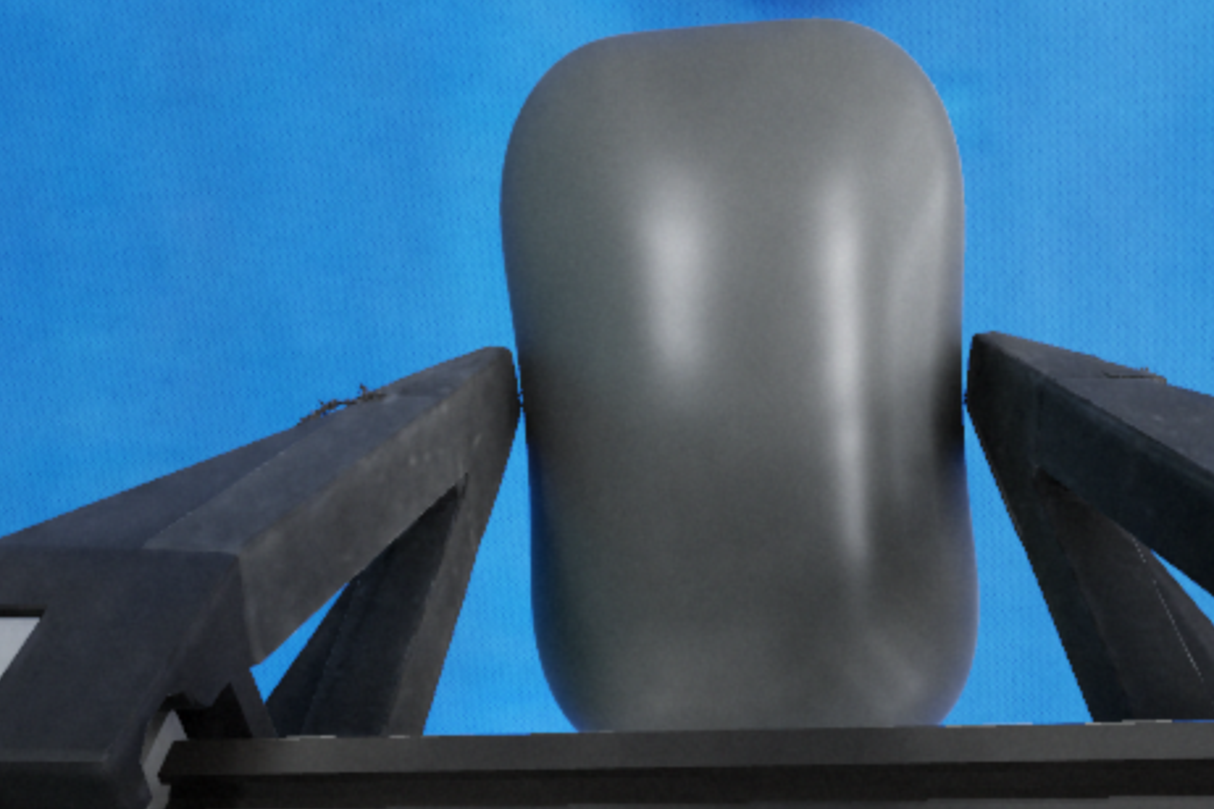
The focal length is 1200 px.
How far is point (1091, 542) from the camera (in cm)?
13.7
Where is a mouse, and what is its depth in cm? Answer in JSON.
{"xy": [797, 471], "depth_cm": 14.7}
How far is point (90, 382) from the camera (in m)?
0.33
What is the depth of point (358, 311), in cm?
31.9
